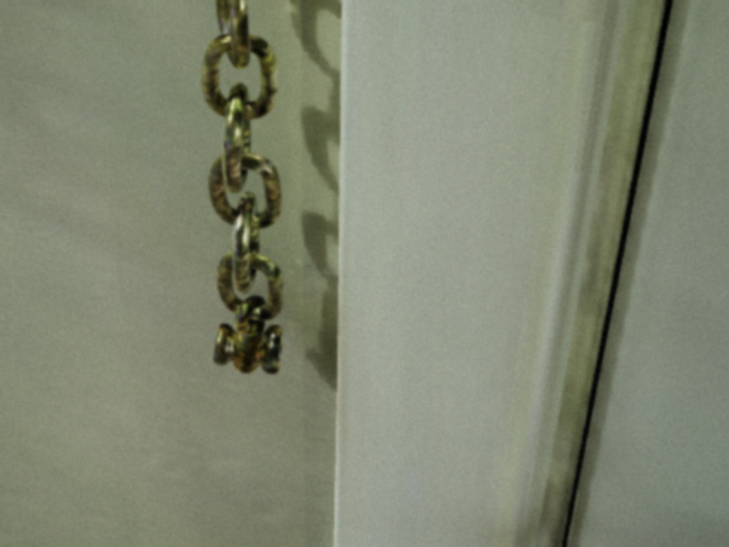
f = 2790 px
the spot at pixel [91, 130] camera distance ... 55.7 cm
the chain link near [257, 341] z-depth ... 57.0 cm
measured depth of the spot at pixel [174, 128] ... 54.2 cm
farther item, the spot at pixel [440, 440] vs the spot at pixel [202, 445] ... the spot at pixel [202, 445]
the spot at pixel [686, 523]-the spot at pixel [568, 148] closer to camera ... the spot at pixel [568, 148]
depth reading for the spot at pixel [131, 61] ... 52.8 cm
